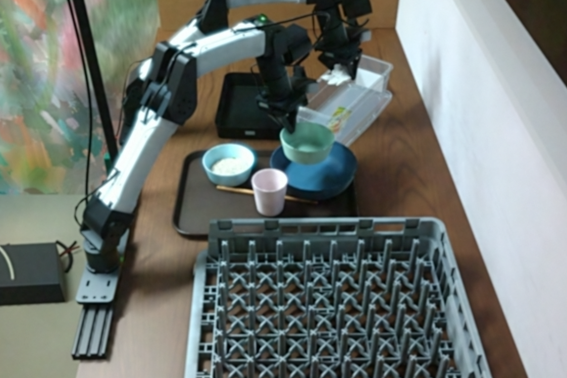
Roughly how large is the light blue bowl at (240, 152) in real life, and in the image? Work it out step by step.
Actual size: about 11.4 cm
Edge pixels: (204, 165), (251, 165)
Apparent size = 251 - 204 = 47 px
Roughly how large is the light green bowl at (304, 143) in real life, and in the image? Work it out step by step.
Actual size: about 11.7 cm
Edge pixels: (282, 143), (333, 143)
Apparent size = 333 - 282 = 51 px
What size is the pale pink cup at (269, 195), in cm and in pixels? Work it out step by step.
Actual size: about 10.3 cm
Edge pixels: (269, 169), (269, 216)
Apparent size = 216 - 169 = 47 px
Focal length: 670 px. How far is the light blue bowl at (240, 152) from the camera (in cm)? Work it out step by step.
Distance = focal length * actual size / apparent size = 670 * 11.4 / 47 = 162.5 cm
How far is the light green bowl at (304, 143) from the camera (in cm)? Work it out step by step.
Distance = focal length * actual size / apparent size = 670 * 11.7 / 51 = 153.7 cm
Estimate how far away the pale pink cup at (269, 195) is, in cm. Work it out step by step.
Distance = focal length * actual size / apparent size = 670 * 10.3 / 47 = 146.8 cm
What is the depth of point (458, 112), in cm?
152.4
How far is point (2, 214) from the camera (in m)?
2.628
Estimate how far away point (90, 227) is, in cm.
126.2
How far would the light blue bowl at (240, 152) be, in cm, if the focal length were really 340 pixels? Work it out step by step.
Distance = focal length * actual size / apparent size = 340 * 11.4 / 47 = 82.5 cm
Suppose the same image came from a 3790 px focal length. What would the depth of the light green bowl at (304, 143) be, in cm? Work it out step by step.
Distance = focal length * actual size / apparent size = 3790 * 11.7 / 51 = 869.5 cm
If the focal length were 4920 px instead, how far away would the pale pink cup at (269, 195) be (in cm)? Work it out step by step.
Distance = focal length * actual size / apparent size = 4920 * 10.3 / 47 = 1078.2 cm
